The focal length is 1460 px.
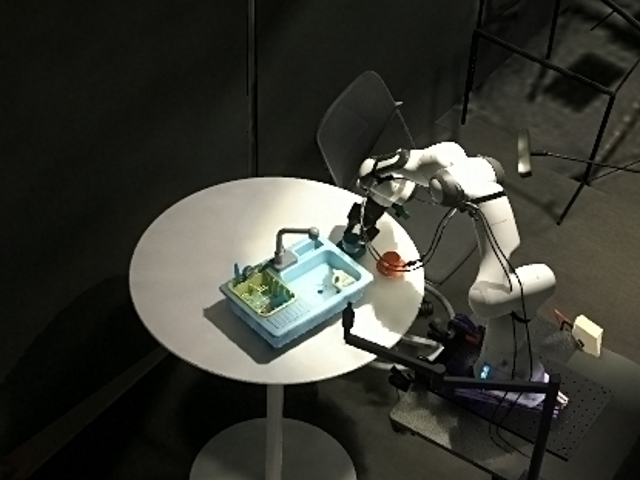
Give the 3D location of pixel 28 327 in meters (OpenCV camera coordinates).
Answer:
(-0.993, 0.300, 5.010)

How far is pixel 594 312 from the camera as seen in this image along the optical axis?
19.578 feet

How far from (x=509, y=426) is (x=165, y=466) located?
1.653m

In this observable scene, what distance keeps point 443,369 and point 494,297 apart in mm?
324

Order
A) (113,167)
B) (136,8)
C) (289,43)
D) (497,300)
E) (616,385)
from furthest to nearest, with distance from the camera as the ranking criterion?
(289,43), (113,167), (136,8), (616,385), (497,300)

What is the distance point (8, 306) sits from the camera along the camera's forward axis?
4871mm

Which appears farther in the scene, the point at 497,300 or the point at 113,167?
the point at 113,167

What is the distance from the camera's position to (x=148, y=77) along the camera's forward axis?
15.884 ft

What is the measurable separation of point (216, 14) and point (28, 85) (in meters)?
0.799

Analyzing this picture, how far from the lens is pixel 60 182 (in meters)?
4.764

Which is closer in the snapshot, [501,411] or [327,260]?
[501,411]

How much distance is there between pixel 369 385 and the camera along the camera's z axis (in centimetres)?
563.1

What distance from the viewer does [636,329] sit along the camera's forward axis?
590.5 centimetres

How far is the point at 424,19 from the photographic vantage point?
6.273m

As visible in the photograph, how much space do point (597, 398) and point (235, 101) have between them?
5.990 feet

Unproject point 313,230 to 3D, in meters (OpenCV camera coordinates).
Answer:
(-0.018, -0.027, 4.244)

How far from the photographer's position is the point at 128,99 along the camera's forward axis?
15.806 feet
